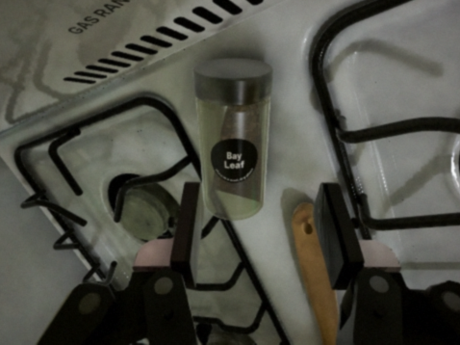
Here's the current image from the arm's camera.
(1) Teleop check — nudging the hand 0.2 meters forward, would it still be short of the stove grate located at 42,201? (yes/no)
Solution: No
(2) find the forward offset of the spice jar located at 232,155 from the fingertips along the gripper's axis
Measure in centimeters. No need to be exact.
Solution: 4 centimeters
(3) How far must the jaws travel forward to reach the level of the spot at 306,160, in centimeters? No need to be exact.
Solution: 6 centimeters
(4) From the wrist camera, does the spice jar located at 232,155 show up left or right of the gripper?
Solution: Left
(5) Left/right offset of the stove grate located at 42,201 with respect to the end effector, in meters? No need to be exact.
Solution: Left: 0.20 meters
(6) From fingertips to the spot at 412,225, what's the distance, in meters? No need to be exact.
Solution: 0.09 meters
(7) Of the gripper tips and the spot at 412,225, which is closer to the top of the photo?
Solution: The gripper tips
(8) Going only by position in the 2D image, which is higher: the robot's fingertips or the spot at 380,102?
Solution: The spot at 380,102
